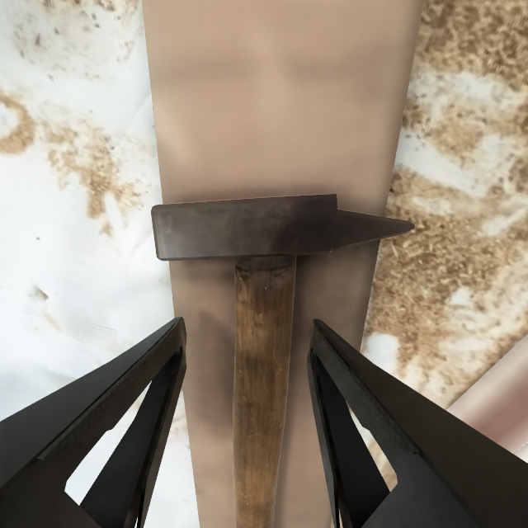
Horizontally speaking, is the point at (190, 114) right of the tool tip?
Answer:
No.
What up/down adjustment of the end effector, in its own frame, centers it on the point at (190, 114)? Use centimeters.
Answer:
8.3 up
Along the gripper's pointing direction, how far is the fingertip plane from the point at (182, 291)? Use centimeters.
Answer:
2.2
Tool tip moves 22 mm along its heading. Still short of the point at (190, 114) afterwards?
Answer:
Yes.
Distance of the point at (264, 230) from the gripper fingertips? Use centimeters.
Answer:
4.5
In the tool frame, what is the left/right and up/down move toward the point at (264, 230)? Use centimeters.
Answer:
0.8 right; 4.3 up
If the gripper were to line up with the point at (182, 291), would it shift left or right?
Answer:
left
